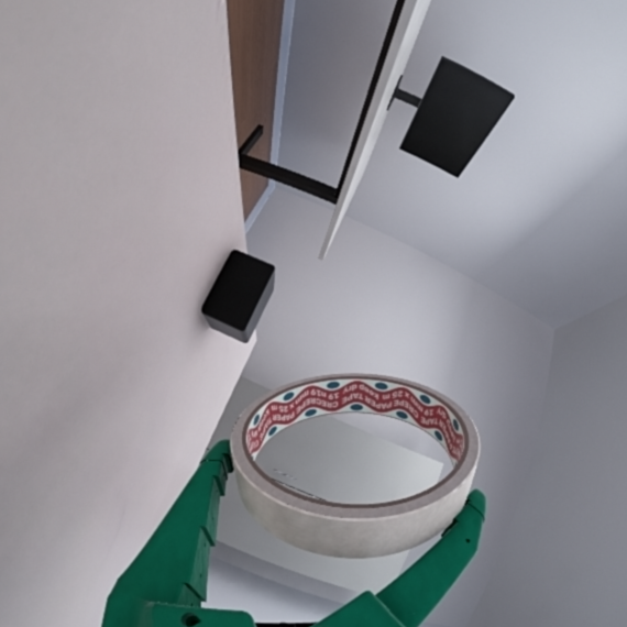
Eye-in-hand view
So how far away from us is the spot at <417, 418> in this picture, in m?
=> It's 0.15 m away.
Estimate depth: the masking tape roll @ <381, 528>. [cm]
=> Approximately 8 cm.
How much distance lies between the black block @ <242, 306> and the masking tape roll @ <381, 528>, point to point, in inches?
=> The distance is about 6 in.
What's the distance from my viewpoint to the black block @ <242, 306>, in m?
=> About 0.21 m from the camera.
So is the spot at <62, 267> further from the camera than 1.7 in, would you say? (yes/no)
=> Yes.
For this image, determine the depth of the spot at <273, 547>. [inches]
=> 65 in, roughly.
